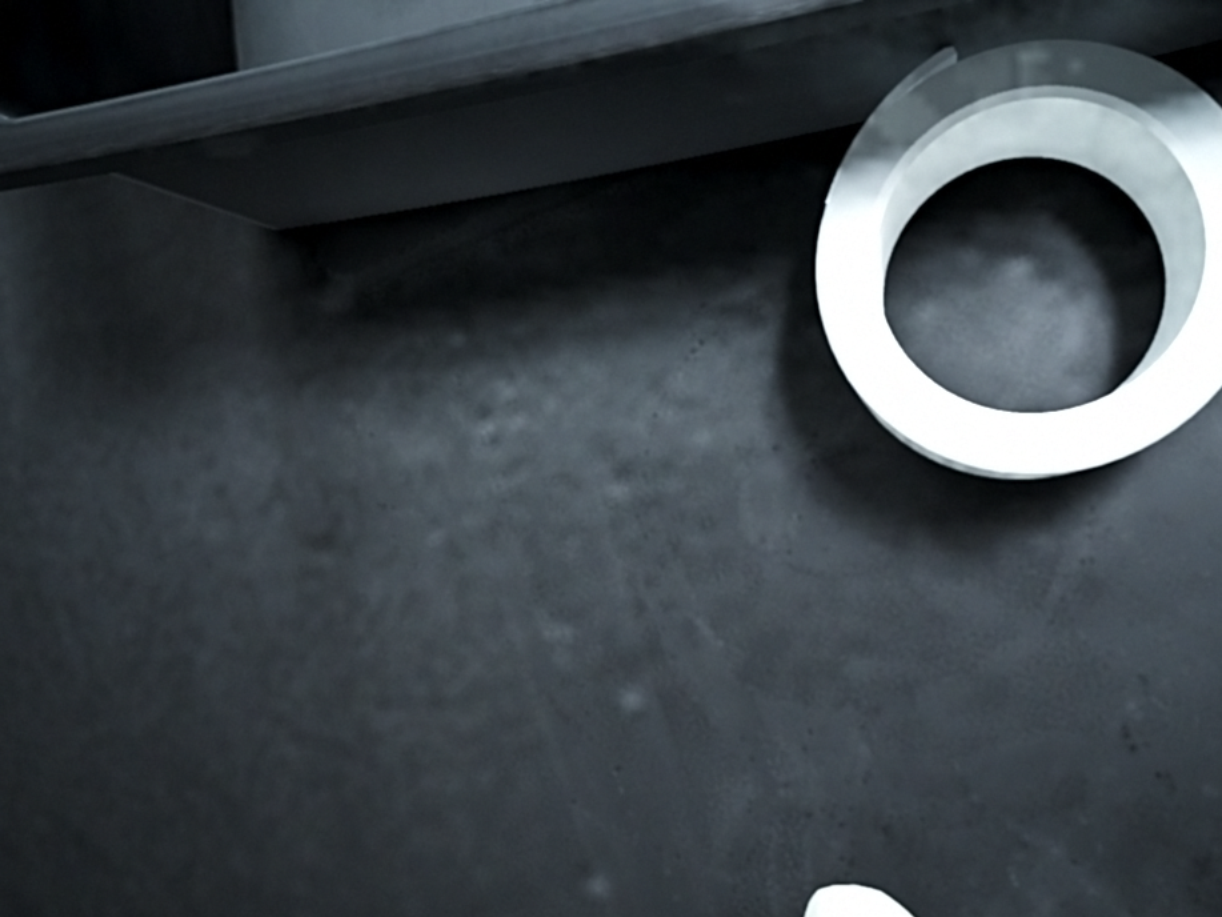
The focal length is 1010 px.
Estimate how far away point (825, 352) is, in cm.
13.5
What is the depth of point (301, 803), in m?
0.155
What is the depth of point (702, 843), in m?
0.140
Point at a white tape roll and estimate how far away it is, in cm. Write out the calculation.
Pixel: (1200, 157)
Edges: (1045, 39), (1045, 476)
Size in pixels = 476 - 39 = 437 px
Real size ~ 4.7 cm
Depth = focal length * real size / size in pixels = 1010 * 4.7 / 437 = 10.9 cm
